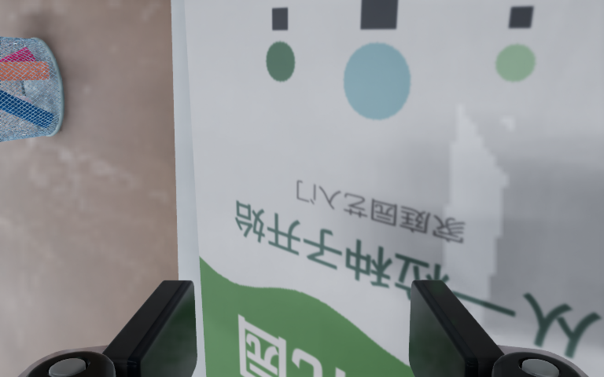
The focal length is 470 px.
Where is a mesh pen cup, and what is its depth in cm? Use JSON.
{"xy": [54, 105], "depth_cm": 38.4}
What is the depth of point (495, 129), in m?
0.111
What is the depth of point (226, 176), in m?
0.180
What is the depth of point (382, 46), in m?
0.125
